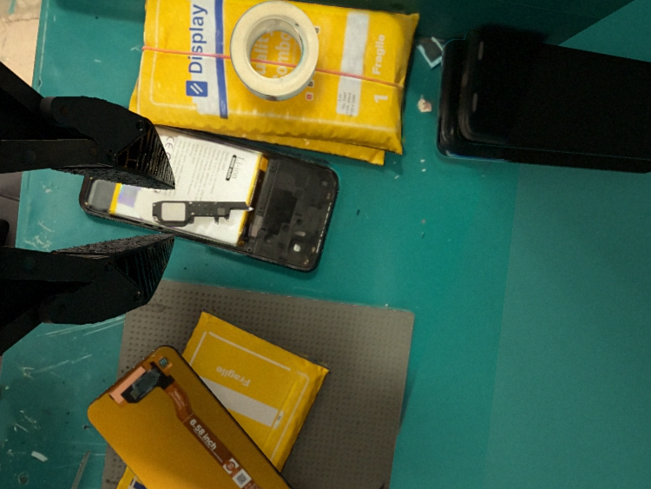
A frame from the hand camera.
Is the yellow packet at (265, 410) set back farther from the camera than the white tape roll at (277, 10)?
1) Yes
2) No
1)
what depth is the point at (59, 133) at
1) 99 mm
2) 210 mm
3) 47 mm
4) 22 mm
1)
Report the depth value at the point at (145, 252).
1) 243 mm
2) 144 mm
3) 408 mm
2)
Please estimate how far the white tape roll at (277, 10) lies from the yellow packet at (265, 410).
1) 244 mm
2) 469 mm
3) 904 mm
1)
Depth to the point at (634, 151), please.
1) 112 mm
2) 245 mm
2)
